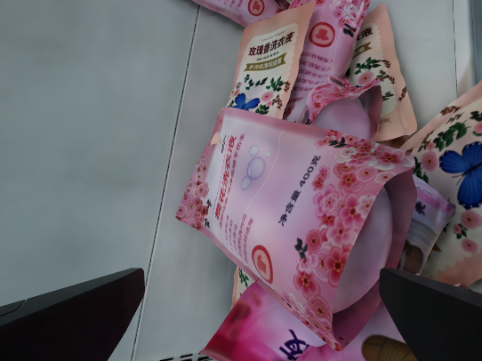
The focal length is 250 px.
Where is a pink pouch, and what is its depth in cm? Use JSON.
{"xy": [317, 211], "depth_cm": 13.0}
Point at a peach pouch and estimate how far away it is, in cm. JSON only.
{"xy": [260, 76], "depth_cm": 27.9}
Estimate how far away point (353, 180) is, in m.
0.12
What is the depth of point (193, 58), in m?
0.35
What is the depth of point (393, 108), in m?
0.21
